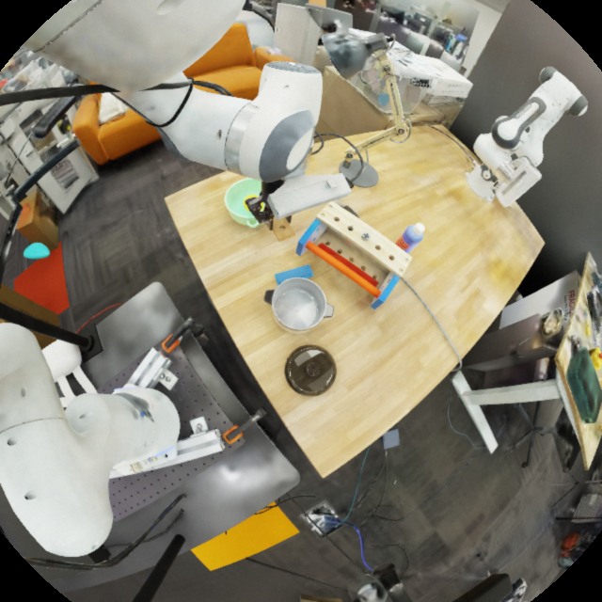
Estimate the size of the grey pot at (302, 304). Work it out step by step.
Physical size ≈ 12.9 cm
Edges: (274, 317), (322, 290)
Size in pixels = √((322 − 274)² + (317 − 290)²) = 55 px
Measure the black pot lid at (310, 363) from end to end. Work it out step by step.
Physical size ≈ 12.2 cm
Edges: (310, 344), (310, 396)
Size in pixels = 396 − 344 = 52 px
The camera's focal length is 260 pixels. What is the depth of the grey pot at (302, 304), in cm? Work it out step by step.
Distance from the camera = focal length × physical size ÷ size in pixels = 260 × 12.9 ÷ 55 = 61.0 cm
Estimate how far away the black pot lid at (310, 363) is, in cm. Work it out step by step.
Distance from the camera = focal length × physical size ÷ size in pixels = 260 × 12.2 ÷ 52 = 61.0 cm
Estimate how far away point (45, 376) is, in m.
0.166
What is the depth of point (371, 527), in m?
1.056
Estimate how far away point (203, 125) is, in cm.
22.9
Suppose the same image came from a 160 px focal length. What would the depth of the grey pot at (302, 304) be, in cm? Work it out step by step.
Distance from the camera = focal length × physical size ÷ size in pixels = 160 × 12.9 ÷ 55 = 37.5 cm
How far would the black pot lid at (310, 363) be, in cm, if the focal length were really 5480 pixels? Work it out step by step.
Distance from the camera = focal length × physical size ÷ size in pixels = 5480 × 12.2 ÷ 52 = 1285.7 cm
